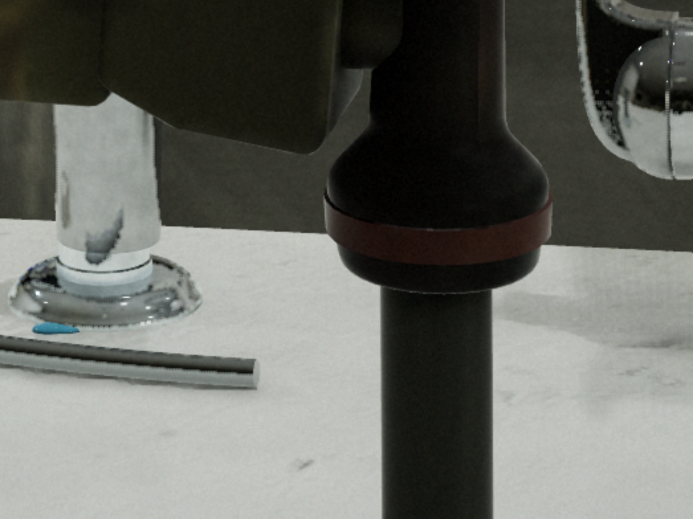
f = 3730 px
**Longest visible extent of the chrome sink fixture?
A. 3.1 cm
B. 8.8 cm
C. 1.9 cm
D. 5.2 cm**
D

